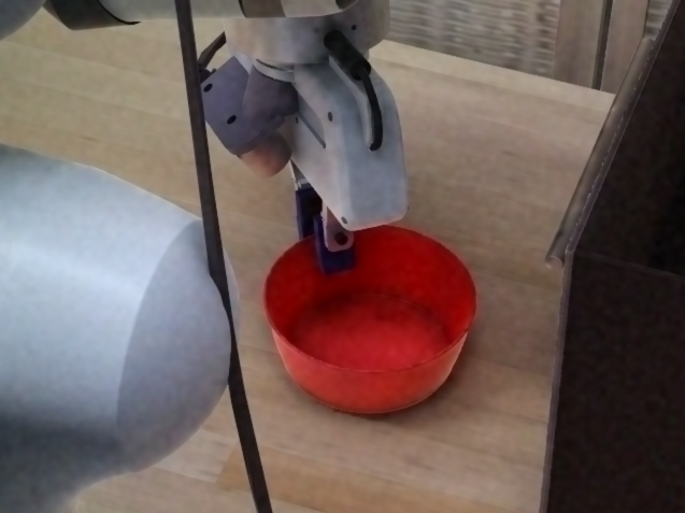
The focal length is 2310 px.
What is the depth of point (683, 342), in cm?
105.5
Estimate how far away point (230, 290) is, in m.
0.819
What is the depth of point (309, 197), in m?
1.306
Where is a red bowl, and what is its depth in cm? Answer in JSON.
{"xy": [383, 345], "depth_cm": 131.5}
